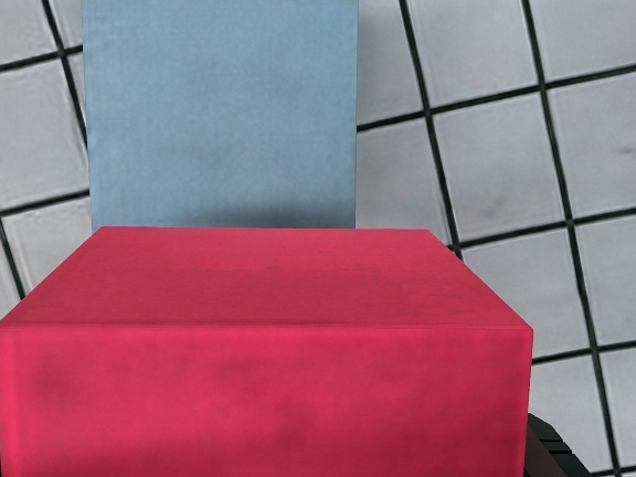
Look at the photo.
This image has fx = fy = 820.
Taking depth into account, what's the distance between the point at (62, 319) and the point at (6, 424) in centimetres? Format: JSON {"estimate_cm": 1.6}
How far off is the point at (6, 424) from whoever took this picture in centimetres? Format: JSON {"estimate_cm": 10.6}
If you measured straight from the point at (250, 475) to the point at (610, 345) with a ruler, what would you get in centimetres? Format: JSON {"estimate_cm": 21.7}
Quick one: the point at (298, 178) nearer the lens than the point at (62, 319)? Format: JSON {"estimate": false}
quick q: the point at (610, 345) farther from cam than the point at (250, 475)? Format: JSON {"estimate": true}
